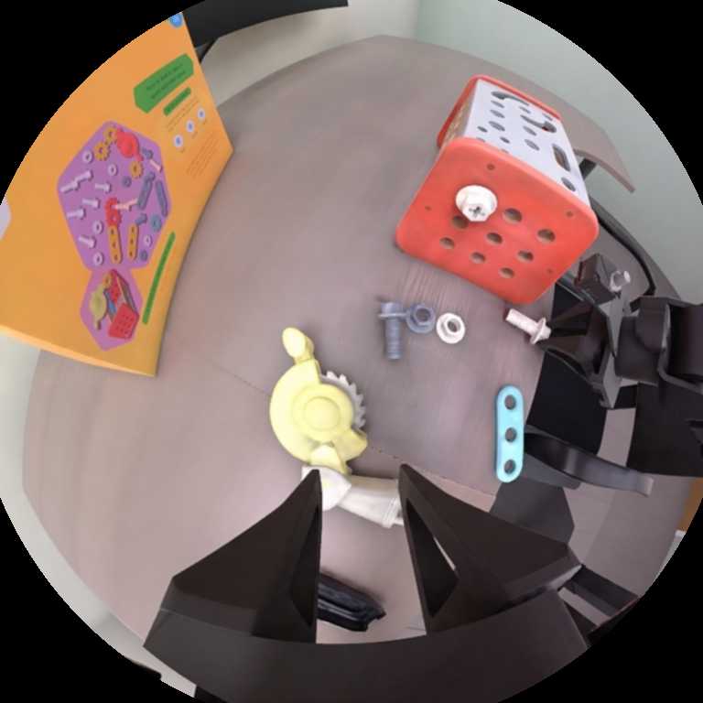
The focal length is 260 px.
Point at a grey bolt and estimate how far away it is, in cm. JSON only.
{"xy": [394, 310], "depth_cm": 23.7}
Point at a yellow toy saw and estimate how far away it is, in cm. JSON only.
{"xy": [322, 403], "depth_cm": 19.7}
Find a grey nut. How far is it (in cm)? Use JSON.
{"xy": [425, 327], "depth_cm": 25.7}
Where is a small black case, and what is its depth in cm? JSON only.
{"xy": [338, 601], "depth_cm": 19.5}
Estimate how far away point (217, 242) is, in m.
0.286
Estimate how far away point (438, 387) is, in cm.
24.9
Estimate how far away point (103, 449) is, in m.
0.228
